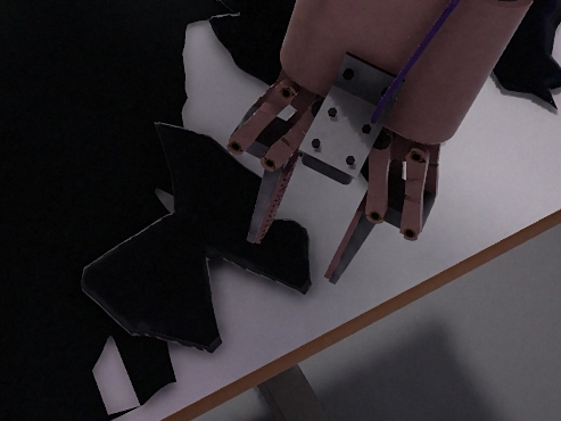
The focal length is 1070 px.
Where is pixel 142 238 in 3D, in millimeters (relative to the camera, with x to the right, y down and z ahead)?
(-75, 15, 579)

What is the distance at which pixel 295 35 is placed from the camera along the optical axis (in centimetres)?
45.6

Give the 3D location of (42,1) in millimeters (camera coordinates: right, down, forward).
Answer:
(-142, -124, 638)

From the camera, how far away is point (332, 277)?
0.556m

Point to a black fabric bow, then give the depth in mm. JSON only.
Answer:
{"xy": [212, 197], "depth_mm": 600}

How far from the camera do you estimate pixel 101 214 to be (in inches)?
23.25

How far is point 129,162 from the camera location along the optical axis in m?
0.609

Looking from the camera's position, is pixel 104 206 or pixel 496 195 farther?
pixel 496 195

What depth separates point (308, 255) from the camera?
23.72 inches

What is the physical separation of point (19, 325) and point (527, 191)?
1.009 feet

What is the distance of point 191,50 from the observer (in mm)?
653

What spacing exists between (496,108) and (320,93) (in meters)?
0.232

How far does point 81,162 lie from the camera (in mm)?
601

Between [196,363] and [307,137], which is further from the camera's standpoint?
[196,363]

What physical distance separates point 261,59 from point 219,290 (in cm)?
14.9

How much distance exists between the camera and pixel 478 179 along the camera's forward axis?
644 millimetres

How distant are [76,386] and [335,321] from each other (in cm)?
14.5

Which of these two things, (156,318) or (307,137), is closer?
(307,137)
